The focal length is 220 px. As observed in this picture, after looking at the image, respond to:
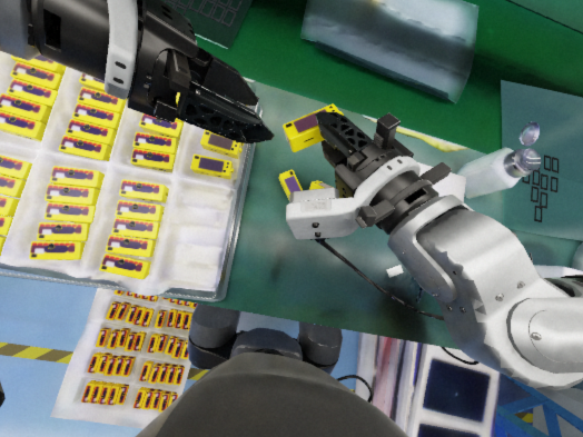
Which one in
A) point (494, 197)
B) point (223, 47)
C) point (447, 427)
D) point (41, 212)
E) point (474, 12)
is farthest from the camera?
point (447, 427)

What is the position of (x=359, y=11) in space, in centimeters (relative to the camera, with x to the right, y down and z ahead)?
(14.1, -41.5, 45.6)

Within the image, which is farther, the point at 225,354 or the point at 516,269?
the point at 225,354

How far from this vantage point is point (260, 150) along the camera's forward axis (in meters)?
0.400

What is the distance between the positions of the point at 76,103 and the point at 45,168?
11.4 centimetres

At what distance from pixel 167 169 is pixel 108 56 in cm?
24.7

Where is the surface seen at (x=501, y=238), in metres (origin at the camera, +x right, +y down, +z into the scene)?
(0.125, 0.012, 0.125)

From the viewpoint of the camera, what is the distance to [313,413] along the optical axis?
13.2cm

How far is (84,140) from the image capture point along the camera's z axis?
1.122 ft

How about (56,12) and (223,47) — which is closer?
(56,12)

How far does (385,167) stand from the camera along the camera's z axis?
16.4 centimetres

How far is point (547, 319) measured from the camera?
112mm

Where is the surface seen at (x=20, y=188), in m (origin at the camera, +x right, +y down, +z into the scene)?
(-0.381, -0.041, 0.323)

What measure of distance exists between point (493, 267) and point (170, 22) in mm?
236

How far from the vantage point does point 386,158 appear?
17.1 centimetres

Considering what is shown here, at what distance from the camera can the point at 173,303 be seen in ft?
2.697

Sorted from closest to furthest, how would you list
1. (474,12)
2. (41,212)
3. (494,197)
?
(41,212) < (494,197) < (474,12)

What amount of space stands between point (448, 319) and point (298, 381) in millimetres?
124

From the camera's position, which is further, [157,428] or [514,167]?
[514,167]

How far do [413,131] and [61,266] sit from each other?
63.9 centimetres

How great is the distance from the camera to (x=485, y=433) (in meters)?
0.742

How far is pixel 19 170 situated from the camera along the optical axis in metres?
0.325

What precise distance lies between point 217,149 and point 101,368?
921 mm
